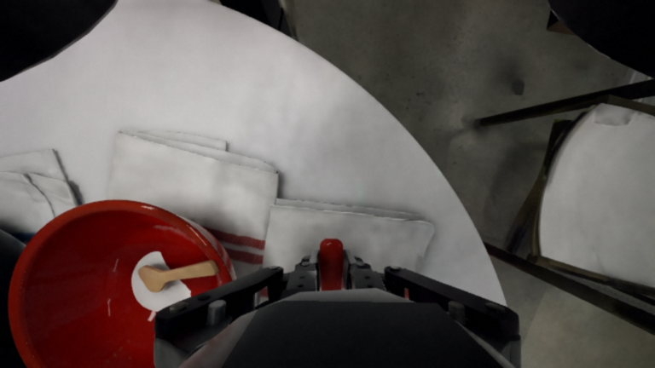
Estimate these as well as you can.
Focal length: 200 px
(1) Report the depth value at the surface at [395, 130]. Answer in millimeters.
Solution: About 187 millimeters.
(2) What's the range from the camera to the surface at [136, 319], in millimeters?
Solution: Roughly 184 millimeters.
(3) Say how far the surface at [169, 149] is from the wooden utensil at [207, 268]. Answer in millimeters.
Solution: Around 115 millimeters, point to point.
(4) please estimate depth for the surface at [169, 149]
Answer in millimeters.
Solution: The camera is 179 millimeters from the surface at [169, 149].
